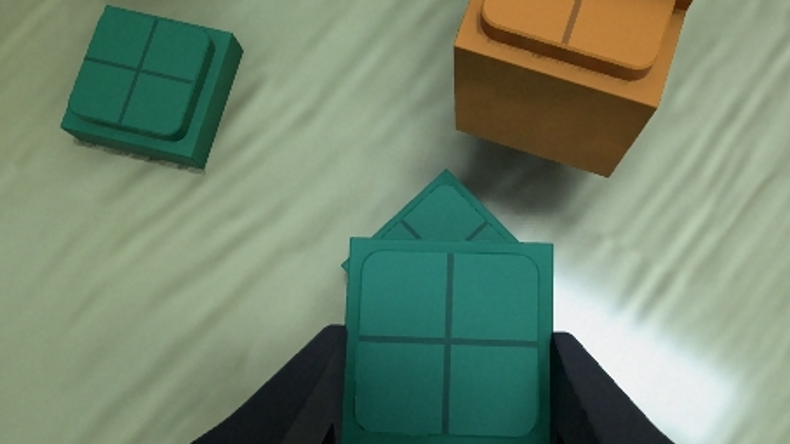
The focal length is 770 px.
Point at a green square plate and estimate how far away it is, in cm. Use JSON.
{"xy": [489, 305], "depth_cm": 11.2}
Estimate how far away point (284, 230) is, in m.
0.178
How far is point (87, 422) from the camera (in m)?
0.169
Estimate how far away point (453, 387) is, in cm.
11.0
